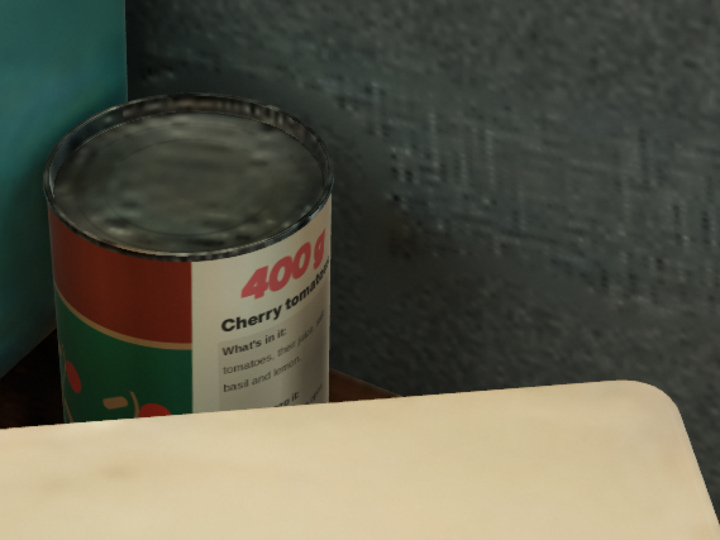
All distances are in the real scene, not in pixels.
From the spot at pixel (663, 73), how far is the spot at pixel (165, 204)? No need to be exact. 11 centimeters
From the spot at pixel (325, 367), how far is the spot at pixel (343, 186)? No need to be exact. 5 centimeters
From the spot at pixel (285, 272), how far is the spot at pixel (296, 70)? No need to be exact. 7 centimeters
Estimate the camera's range to the spot at pixel (663, 73). No need to be exact. 48 centimeters
Depth estimate for the spot at pixel (285, 272), please. No need to be exact. 48 centimeters
Is the spot at pixel (343, 186) more than 120 centimeters from where the picture was taken? No
